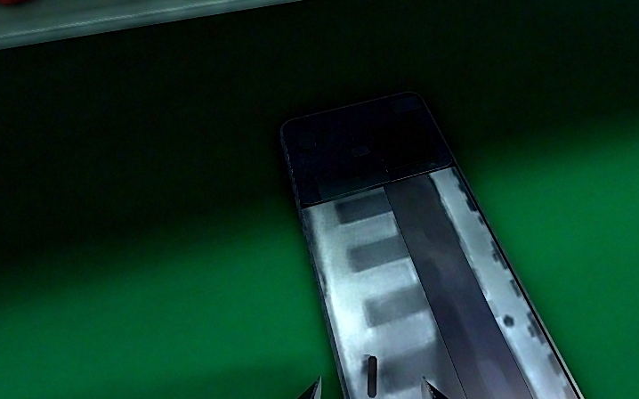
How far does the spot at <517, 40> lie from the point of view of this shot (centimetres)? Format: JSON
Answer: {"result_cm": 19.3}
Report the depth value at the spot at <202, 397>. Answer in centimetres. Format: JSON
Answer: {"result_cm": 13.3}
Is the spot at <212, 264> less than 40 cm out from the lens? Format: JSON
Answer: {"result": true}
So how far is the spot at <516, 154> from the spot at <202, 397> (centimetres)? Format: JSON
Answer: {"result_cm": 16.3}
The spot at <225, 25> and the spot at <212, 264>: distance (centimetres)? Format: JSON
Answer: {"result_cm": 15.0}
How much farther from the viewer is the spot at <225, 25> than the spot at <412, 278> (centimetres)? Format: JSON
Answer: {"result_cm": 8.2}
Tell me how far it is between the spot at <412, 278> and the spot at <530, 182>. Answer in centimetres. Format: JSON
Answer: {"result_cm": 7.4}
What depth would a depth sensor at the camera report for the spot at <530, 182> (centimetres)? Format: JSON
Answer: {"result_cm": 15.3}
